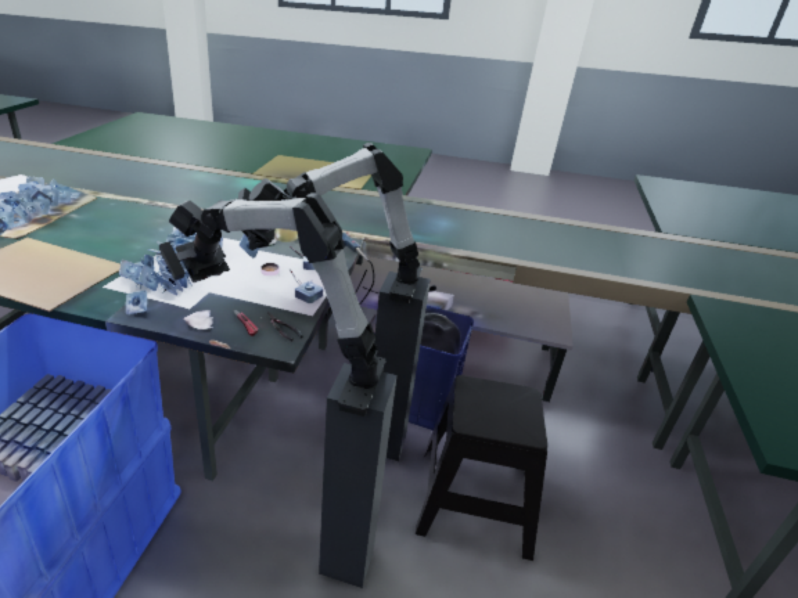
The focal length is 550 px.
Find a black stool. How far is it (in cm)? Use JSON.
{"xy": [503, 411], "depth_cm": 169.8}
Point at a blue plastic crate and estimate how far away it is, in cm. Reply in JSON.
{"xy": [122, 526], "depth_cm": 158.8}
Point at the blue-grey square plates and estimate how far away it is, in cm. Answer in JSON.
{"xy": [25, 208], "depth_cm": 203.0}
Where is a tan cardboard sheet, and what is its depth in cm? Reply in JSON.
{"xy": [22, 266], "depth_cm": 174.1}
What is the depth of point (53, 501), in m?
1.266
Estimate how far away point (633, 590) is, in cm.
168.7
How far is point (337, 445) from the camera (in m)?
1.370
